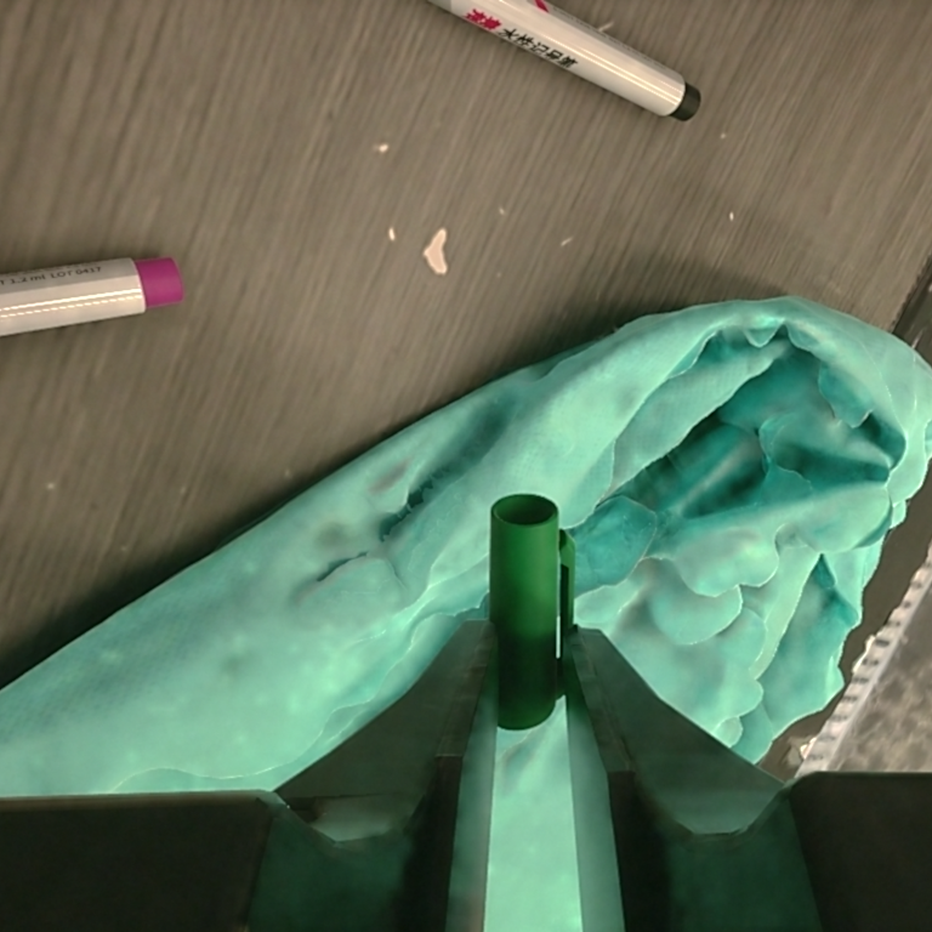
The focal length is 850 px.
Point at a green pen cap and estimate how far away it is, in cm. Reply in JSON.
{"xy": [512, 545], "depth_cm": 12.9}
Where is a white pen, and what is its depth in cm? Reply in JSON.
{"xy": [601, 55], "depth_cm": 19.3}
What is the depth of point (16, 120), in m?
0.147
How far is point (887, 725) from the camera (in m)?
0.458
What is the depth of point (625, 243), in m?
0.232
